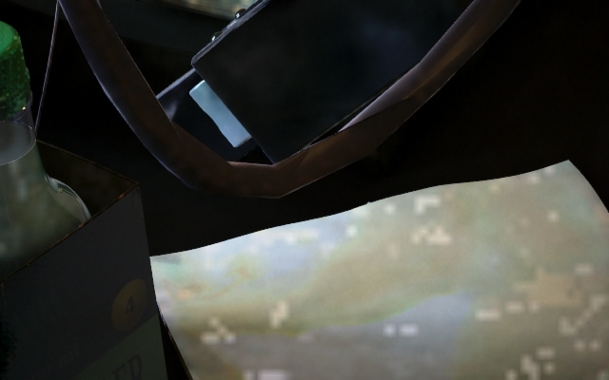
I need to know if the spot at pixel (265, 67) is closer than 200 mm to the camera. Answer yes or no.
No.
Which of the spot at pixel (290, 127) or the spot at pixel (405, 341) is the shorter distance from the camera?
The spot at pixel (290, 127).
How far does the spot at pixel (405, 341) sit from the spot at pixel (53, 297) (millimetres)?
145 mm.
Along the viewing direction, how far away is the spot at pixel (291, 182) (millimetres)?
249 mm.
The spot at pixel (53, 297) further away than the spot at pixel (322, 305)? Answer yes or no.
No.
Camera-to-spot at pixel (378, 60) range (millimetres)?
347 mm.
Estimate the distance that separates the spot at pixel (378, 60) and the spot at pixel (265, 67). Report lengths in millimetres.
23 mm.
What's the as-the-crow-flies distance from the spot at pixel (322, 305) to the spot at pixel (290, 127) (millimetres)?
300 mm.
